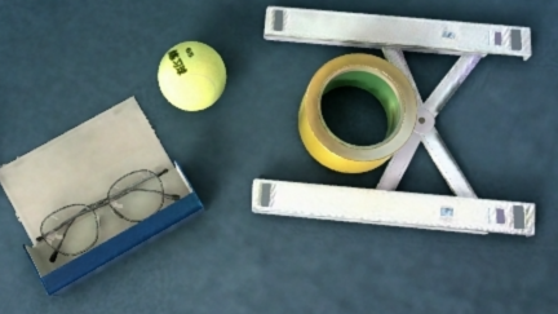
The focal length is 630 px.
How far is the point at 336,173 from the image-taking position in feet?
2.076

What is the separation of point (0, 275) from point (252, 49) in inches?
13.29

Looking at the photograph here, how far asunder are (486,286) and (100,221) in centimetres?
37.9

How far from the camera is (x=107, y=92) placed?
2.061 ft

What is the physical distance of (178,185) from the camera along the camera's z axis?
2.003ft

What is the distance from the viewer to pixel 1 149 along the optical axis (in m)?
0.603

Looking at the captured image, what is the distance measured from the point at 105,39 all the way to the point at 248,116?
16.9 cm

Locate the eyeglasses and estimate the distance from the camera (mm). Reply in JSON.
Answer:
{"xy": [127, 198], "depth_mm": 583}

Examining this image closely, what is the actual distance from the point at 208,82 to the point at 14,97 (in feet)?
0.670

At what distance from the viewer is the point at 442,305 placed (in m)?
0.612

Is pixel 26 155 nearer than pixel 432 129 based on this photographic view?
Yes

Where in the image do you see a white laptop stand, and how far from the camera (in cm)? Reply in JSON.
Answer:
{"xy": [513, 220], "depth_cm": 62.2}

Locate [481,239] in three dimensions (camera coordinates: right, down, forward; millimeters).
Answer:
(198, 82, 632)

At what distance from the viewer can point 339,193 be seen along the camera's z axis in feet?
2.002

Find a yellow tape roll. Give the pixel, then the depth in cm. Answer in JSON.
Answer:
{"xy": [392, 82], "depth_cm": 61.1}

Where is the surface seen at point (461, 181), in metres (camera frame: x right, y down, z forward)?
(0.180, 0.025, 0.638)

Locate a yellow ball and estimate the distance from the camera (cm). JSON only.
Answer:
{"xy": [189, 84], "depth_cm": 57.8}

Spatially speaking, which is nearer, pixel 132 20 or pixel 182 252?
pixel 182 252

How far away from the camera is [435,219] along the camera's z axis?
0.614 meters

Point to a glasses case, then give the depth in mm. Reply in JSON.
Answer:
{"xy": [105, 147], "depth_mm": 612}

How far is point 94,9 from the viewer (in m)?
0.649
